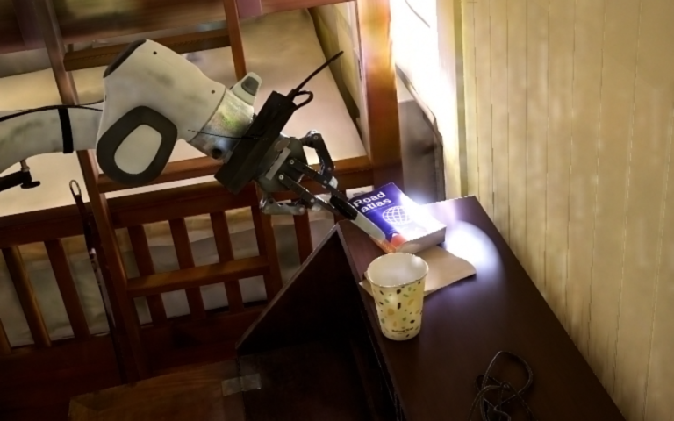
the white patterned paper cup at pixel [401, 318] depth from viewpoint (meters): 1.30
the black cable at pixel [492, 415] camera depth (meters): 1.16
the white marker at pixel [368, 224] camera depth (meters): 1.26
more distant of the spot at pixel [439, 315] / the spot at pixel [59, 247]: spot at pixel [59, 247]
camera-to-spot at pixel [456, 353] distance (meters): 1.29
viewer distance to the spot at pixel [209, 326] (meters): 2.29
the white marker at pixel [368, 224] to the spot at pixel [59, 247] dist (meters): 1.11
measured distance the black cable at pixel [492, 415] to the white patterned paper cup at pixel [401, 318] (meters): 0.21
